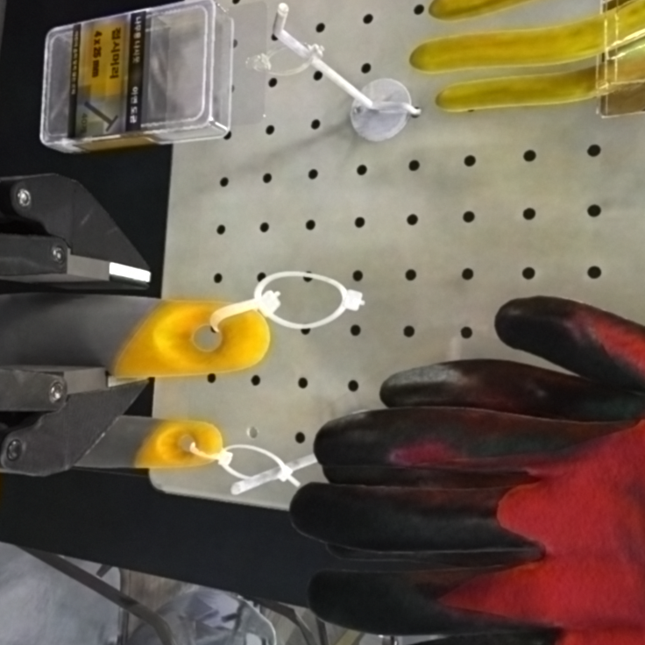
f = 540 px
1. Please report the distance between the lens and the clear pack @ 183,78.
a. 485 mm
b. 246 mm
b
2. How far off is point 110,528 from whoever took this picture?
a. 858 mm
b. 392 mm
b
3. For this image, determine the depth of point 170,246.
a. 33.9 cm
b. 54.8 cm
a
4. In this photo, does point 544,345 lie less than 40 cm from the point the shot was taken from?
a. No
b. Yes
b
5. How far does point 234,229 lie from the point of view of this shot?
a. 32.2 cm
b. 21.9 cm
a
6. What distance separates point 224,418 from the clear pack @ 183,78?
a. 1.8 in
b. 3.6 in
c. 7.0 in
c
